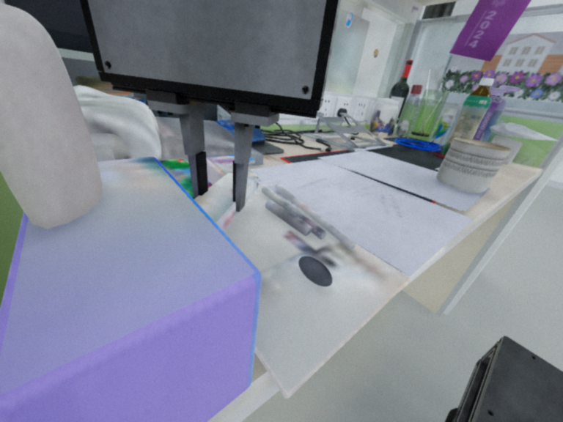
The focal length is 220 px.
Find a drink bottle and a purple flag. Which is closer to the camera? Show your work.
Drink bottle: pixel (479, 98), depth ≈ 59.5 cm
Purple flag: pixel (493, 29), depth ≈ 67.8 cm
Comparison: 59.5 < 67.8
Closer: drink bottle
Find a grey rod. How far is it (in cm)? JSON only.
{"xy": [333, 229], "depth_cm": 23.7}
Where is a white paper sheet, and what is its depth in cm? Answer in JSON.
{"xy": [394, 172], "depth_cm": 47.8}
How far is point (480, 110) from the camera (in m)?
0.60
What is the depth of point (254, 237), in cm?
22.2
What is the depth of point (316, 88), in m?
0.13
